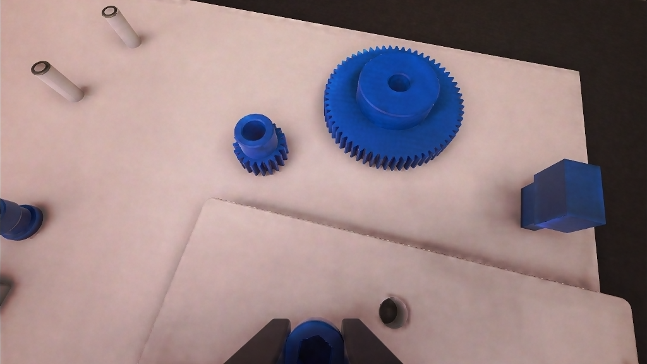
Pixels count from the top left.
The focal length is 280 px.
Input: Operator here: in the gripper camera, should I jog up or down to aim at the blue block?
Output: Up
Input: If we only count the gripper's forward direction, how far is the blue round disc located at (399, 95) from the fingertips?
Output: 5.7 cm
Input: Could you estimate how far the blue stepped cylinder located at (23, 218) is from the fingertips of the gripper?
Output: 12.5 cm
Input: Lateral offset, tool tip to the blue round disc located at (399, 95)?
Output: Right: 3.3 cm
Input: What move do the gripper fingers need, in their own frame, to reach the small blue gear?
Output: Left: 2.5 cm / up: 4.9 cm / forward: 6.2 cm
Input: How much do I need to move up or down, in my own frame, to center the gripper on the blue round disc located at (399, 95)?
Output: Up: 6.6 cm
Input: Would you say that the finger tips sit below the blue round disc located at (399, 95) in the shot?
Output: Yes
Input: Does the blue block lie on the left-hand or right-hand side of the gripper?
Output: Right
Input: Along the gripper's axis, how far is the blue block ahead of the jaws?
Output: 3.1 cm
